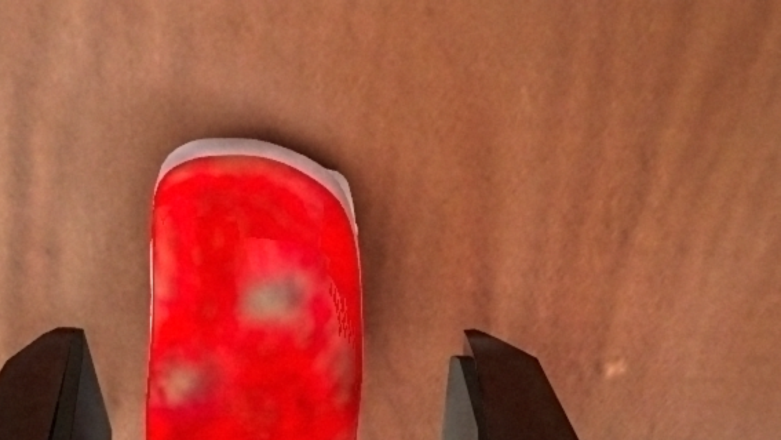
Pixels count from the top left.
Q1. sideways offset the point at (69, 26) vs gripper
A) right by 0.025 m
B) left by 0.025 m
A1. B

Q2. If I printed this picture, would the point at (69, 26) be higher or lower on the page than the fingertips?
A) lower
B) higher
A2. B

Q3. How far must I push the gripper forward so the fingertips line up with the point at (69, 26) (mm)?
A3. 15 mm

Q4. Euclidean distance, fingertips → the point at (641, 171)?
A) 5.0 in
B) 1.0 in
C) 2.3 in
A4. C

